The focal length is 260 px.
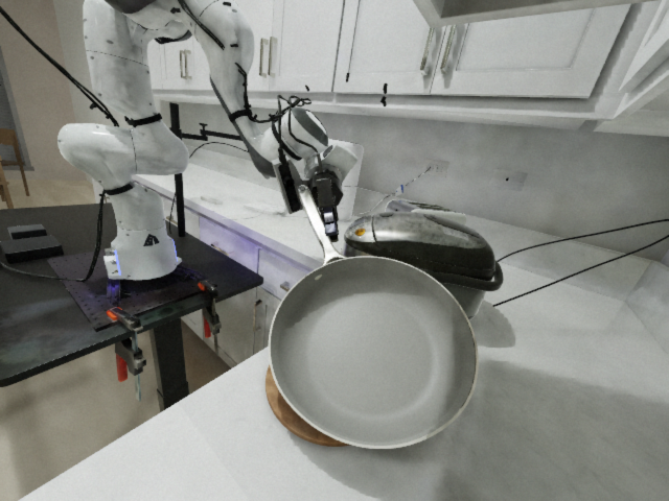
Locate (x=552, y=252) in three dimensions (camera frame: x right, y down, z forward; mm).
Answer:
(813, 6, 953)

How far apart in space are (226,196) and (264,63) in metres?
0.663

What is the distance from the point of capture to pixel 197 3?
47.8cm

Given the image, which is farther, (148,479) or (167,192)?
(167,192)

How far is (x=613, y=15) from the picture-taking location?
56.1cm

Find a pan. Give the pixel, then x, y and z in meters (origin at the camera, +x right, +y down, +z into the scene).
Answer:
(336,371), at (0.002, 0.167, 0.354)

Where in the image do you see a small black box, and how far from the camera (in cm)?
(24,231), 87.6 cm

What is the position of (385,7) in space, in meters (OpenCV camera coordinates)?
(0.167, -0.799, 0.840)

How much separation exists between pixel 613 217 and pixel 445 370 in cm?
98.0

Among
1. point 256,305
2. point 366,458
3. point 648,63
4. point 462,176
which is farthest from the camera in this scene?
point 462,176

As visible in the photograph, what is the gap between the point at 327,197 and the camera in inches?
18.39

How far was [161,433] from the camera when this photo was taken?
281 mm

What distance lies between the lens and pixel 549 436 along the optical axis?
35.2cm

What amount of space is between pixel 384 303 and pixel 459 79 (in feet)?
2.411

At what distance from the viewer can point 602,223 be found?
87.3cm

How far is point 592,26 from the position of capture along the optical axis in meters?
0.582

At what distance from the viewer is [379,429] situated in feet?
0.979

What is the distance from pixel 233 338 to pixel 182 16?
1208mm

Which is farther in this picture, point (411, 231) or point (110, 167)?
point (110, 167)
